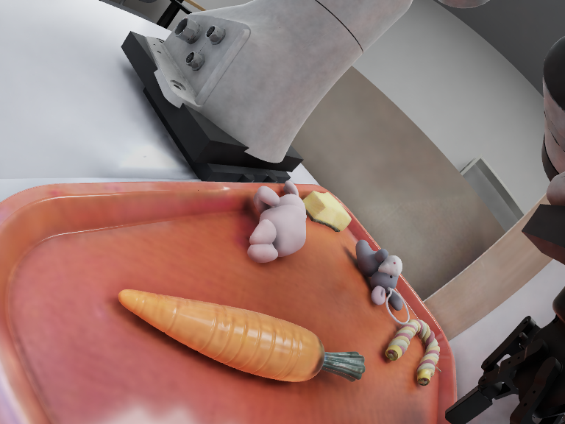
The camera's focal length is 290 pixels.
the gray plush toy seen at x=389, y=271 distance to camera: 29.5cm
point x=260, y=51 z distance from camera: 21.1cm
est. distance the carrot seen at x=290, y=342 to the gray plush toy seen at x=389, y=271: 20.7cm
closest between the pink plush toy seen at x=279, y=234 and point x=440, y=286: the pink plush toy seen at x=279, y=234
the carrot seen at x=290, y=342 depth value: 12.1cm
